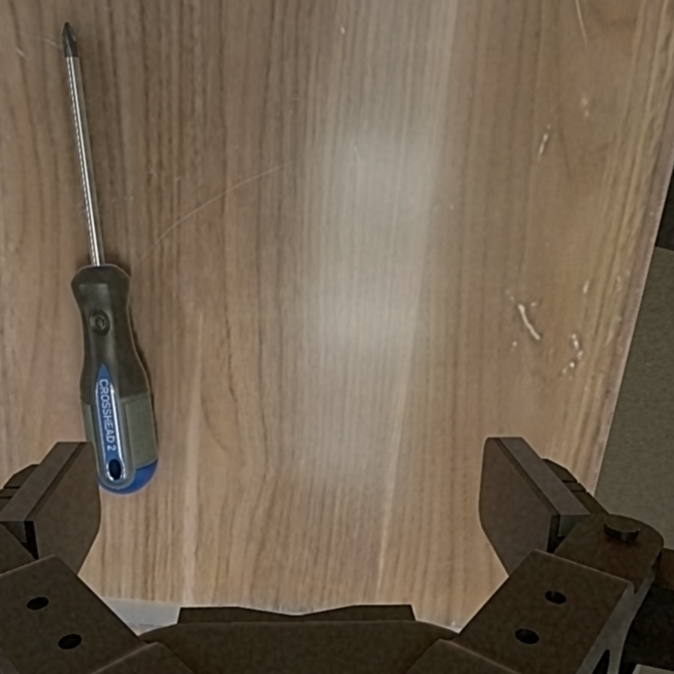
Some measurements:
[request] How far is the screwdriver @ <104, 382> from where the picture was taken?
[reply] 30 cm
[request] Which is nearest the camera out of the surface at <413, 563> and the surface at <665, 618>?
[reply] the surface at <665, 618>
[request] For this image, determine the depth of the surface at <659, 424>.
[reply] 134 cm
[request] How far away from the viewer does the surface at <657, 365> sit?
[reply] 131 cm
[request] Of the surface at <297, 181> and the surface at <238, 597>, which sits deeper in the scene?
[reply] the surface at <238, 597>
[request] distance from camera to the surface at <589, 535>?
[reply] 10 cm
